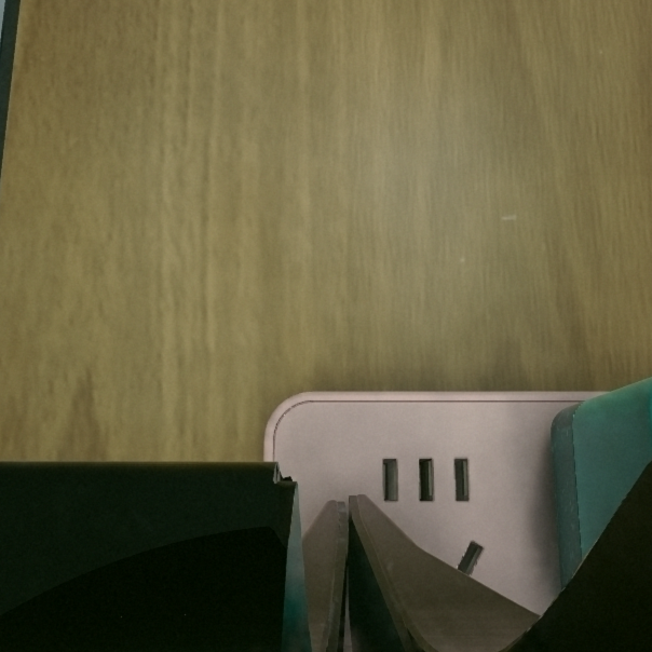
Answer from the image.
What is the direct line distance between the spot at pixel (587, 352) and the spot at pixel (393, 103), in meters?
Approx. 0.072 m.

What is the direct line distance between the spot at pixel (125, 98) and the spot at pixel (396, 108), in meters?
Approx. 0.064 m.

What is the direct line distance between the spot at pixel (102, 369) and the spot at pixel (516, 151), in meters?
Approx. 0.106 m.

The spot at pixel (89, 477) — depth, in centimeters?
Approx. 1.8 cm.

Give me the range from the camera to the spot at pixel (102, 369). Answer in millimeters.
Approx. 166 mm.

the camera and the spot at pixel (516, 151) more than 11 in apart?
No.

